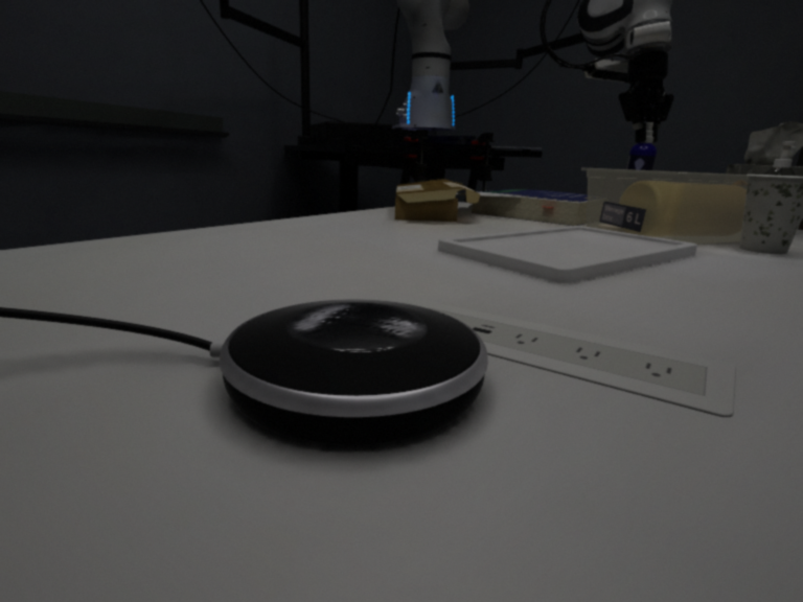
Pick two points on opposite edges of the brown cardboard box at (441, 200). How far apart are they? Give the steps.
Physical size ~ 15.5 cm
Edge pixels: (395, 200), (478, 200)
Size in pixels = 478 - 395 = 83 px
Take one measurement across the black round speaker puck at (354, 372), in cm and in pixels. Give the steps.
Physical size ~ 11.7 cm
Edge pixels: (221, 372), (484, 372)
Size in pixels = 484 - 221 = 263 px
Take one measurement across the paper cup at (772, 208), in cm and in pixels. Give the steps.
Physical size ~ 11.2 cm
Edge pixels: (768, 253), (776, 175)
Size in pixels = sqrt((776 - 768)**2 + (253 - 175)**2) = 78 px
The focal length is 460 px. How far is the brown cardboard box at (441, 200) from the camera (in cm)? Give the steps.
Distance = focal length * physical size / size in pixels = 460 * 15.5 / 83 = 85.9 cm
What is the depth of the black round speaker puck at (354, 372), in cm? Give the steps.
Distance = focal length * physical size / size in pixels = 460 * 11.7 / 263 = 20.5 cm
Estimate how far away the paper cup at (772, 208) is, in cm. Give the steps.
Distance = focal length * physical size / size in pixels = 460 * 11.2 / 78 = 66.1 cm
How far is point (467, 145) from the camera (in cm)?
130.8
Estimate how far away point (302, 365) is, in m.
0.20
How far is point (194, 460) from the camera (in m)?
0.18
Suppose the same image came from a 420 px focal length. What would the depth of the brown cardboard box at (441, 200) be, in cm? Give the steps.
Distance = focal length * physical size / size in pixels = 420 * 15.5 / 83 = 78.4 cm
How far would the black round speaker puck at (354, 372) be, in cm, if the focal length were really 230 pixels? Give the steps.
Distance = focal length * physical size / size in pixels = 230 * 11.7 / 263 = 10.2 cm
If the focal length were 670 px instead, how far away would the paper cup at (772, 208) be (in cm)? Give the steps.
Distance = focal length * physical size / size in pixels = 670 * 11.2 / 78 = 96.2 cm
